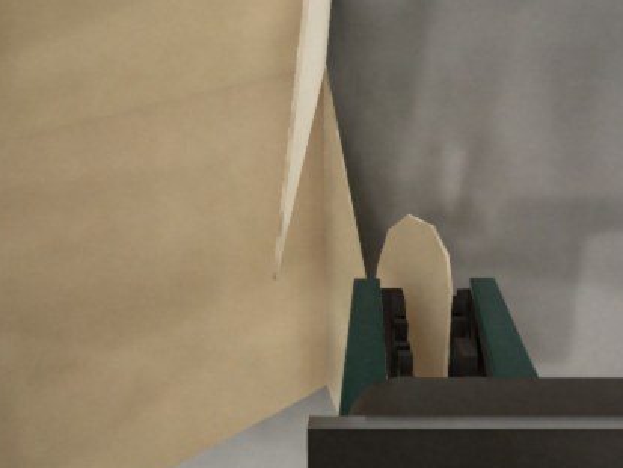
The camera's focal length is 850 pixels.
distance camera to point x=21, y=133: 5in
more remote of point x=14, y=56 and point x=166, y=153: point x=166, y=153
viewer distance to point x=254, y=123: 7in
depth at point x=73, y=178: 6in
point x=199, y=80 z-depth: 6in
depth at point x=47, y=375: 6in
